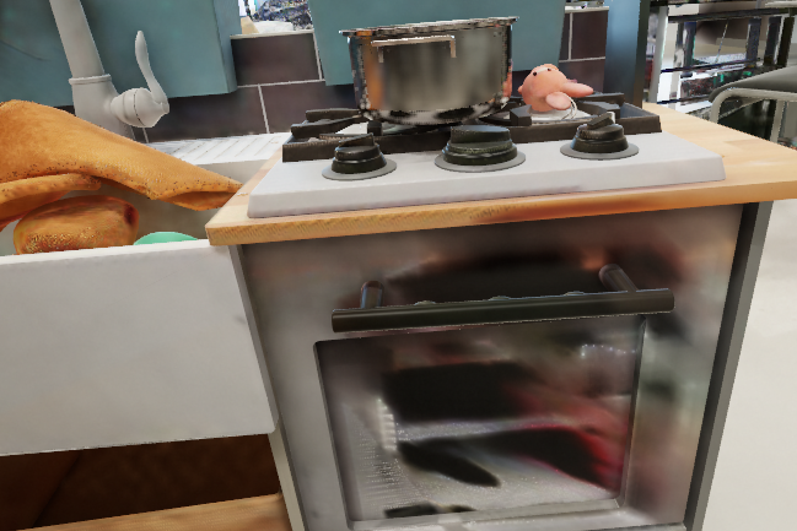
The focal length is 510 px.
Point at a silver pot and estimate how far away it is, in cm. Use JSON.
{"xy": [474, 75], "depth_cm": 33.2}
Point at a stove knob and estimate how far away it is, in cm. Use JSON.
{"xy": [598, 137], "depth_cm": 32.3}
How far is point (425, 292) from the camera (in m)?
0.346
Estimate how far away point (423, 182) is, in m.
0.307
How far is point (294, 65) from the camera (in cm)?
52.5
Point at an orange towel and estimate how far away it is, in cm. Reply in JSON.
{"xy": [48, 160], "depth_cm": 36.2}
